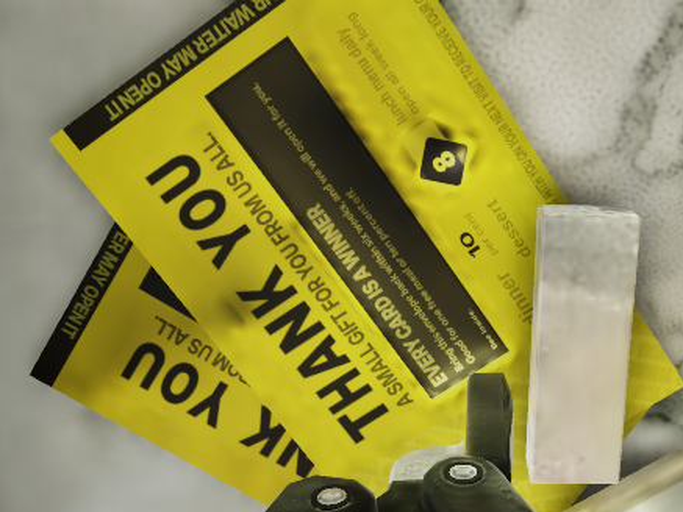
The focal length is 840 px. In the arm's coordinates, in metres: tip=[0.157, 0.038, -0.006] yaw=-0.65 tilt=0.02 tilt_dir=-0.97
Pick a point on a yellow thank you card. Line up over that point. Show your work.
Yellow thank you card: at (108, 366)
Going straight down, the gripper lands at: (588, 325)
Offset right in the picture ≈ -0.133 m
Offset up in the picture ≈ -0.015 m
Picture right, in the arm's axes = (cos(yaw), sin(yaw)) = (cos(-0.65), sin(-0.65)) = (0.796, -0.605)
Picture up, in the arm's axes = (-sin(yaw), cos(yaw)) = (0.605, 0.796)
Move = offset right × picture right + offset up × picture up = -0.133 × (0.796, -0.605) + (-0.015) × (0.605, 0.796) = (-0.115, 0.069) m
New position = tip + move = (0.157, 0.038) + (-0.115, 0.069) = (0.042, 0.107) m
Distance to move = √((-0.115)² + 0.069²) = 0.134 m
Lined up to begin with (within 0.02 m)? 0.134 ≥ 0.02, so no
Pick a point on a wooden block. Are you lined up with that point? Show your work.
Wooden block: at (590, 366)
Going straight down, the gripper lands at: (588, 325)
Offset right in the picture ≈ 0.001 m
Offset up in the picture ≈ -0.011 m
Picture right, in the arm's axes = (cos(yaw), sin(yaw)) = (cos(-0.65), sin(-0.65)) = (0.796, -0.605)
Picture up, in the arm's axes = (-sin(yaw), cos(yaw)) = (0.605, 0.796)
Move = offset right × picture right + offset up × picture up = 0.001 × (0.796, -0.605) + (-0.011) × (0.605, 0.796) = (-0.006, -0.009) m
New position = tip + move = (0.157, 0.038) + (-0.006, -0.009) = (0.151, 0.029) m
Distance to move = √((-0.006)² + (-0.009)²) = 0.011 m
Lined up (within 0.02 m)? 0.011 < 0.02, so yes
